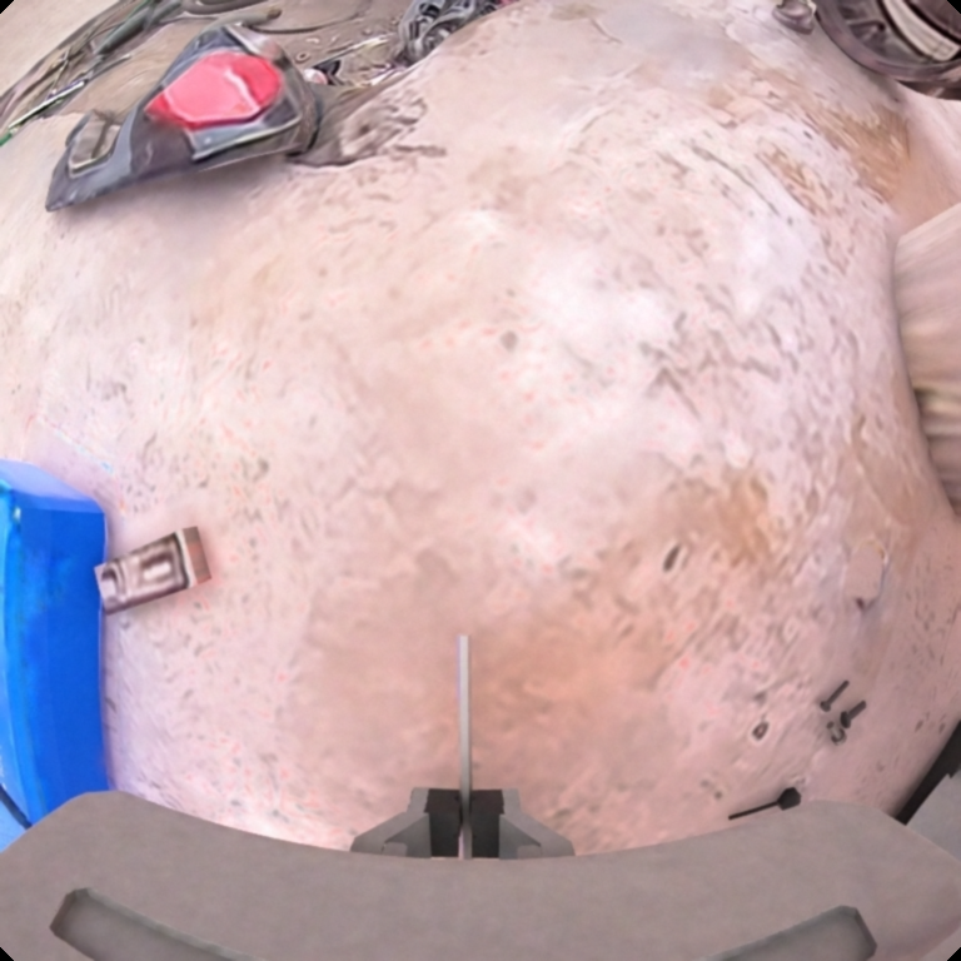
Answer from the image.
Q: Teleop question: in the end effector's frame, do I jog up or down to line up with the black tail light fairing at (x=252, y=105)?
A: up
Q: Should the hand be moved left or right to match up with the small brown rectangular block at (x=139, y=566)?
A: left
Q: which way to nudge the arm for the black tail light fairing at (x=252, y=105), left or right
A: left
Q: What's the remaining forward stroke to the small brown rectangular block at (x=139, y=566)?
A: around 3.9 centimetres
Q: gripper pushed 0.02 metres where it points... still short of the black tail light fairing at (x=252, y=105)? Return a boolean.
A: true
